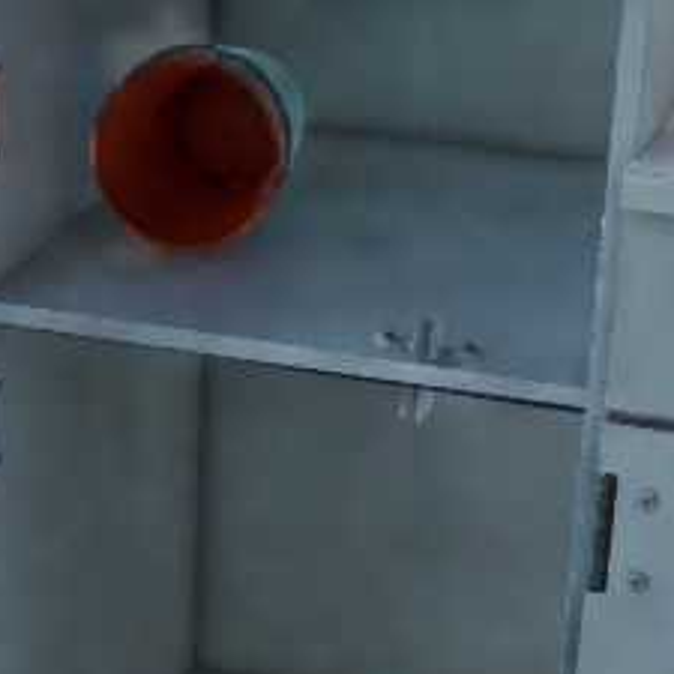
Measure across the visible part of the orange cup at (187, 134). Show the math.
True size ≈ 8.1 cm
Opposite edges: (187, 56), (187, 251)
Apparent size = 251 - 56 = 195 px
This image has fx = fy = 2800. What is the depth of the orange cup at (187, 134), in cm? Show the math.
Distance from the camera = focal length * true size / apparent size = 2800 * 8.1 / 195 = 116.3 cm
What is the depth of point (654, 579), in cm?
100.3
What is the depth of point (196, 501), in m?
1.386
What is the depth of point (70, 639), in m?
1.244
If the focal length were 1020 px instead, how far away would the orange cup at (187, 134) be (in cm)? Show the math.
Distance from the camera = focal length * true size / apparent size = 1020 * 8.1 / 195 = 42.4 cm
